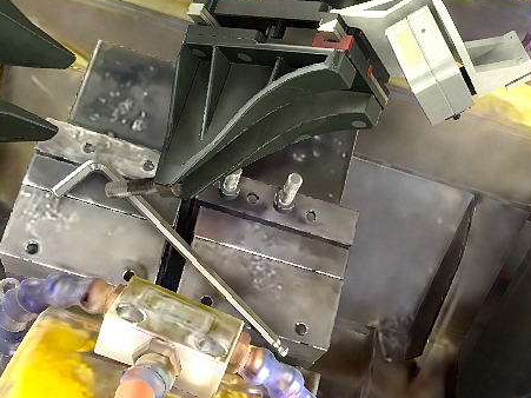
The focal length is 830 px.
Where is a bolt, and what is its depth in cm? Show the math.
Position in the image: (131, 191)
Edges: (104, 188), (183, 186)
Span in pixels = √((183 - 104)² + (188 - 186)²) = 79 px
Real span ≈ 4.8 cm
Distance from the camera = focal length · real span / span in pixels = 830 · 4.8 / 79 = 50.4 cm
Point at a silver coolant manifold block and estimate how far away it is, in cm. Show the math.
Position in the image: (213, 330)
Edges: (107, 311), (228, 362)
Span in pixels = √((228 - 107)² + (362 - 311)²) = 131 px
Real span ≈ 5.0 cm
Distance from the camera = focal length · real span / span in pixels = 830 · 5.0 / 131 = 31.7 cm
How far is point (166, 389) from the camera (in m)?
0.308
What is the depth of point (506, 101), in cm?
77.4
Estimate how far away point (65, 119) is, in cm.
97.3
